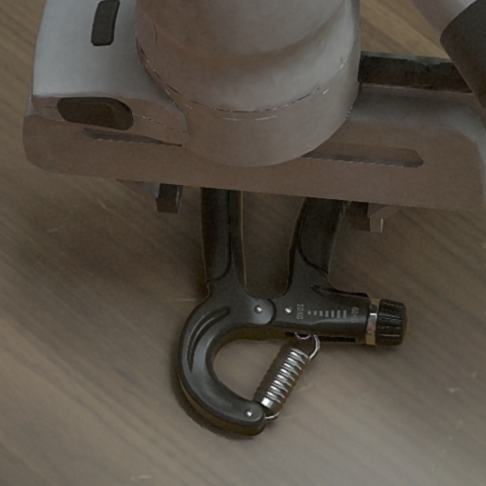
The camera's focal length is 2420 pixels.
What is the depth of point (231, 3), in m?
0.859
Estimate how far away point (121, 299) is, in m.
1.112
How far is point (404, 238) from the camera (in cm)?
112.0
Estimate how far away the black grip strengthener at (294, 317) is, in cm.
108.6
